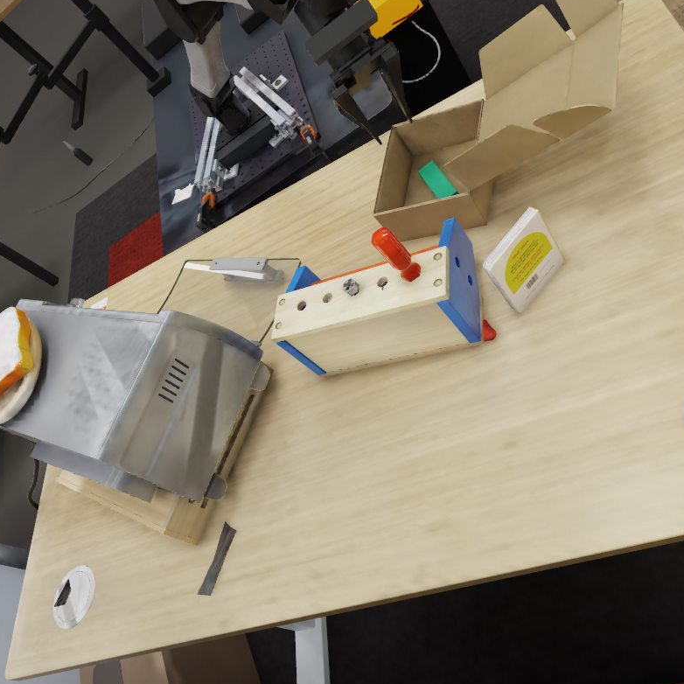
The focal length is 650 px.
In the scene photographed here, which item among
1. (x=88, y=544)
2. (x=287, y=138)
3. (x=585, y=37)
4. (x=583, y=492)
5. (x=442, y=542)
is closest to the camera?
(x=583, y=492)

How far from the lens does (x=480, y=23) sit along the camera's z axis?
237.2 centimetres

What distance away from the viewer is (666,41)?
88.5 cm

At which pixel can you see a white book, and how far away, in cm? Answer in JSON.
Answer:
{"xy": [506, 264], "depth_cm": 74.9}

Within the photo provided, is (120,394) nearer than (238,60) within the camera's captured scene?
Yes

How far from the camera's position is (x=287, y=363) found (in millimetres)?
987

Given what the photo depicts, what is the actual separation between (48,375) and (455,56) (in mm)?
1550

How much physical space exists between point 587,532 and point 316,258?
23.69 inches

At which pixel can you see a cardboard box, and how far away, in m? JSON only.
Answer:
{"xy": [558, 72], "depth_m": 0.808}

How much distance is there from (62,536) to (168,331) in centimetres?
52.2

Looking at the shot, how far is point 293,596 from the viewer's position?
79.3 centimetres

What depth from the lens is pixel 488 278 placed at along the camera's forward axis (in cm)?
85.9

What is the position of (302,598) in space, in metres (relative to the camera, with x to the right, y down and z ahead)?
(-0.049, 0.311, 0.784)

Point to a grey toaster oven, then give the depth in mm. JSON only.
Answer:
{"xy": [127, 394], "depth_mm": 750}

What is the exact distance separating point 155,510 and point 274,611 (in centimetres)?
22.3

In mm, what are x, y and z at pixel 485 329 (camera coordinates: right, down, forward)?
(178, -16, 815)

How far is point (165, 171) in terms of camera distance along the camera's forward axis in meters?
1.588

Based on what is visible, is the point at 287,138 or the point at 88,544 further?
the point at 287,138

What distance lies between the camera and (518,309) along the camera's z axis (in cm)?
79.8

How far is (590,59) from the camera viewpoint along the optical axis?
761 mm
